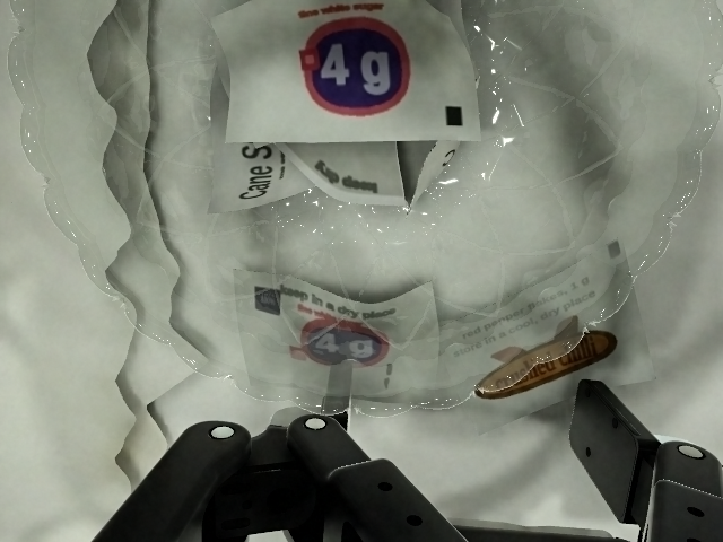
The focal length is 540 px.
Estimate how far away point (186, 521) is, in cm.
8.7
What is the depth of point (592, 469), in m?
0.147
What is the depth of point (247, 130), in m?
0.126
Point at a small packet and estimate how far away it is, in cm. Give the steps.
Pixel: (356, 72)
Edge pixels: (229, 71), (474, 71)
Apparent size = 474 - 229 = 245 px
Real size ~ 5.6 cm
Distance from the camera = focal length * real size / apparent size = 540 * 5.6 / 245 = 12.3 cm
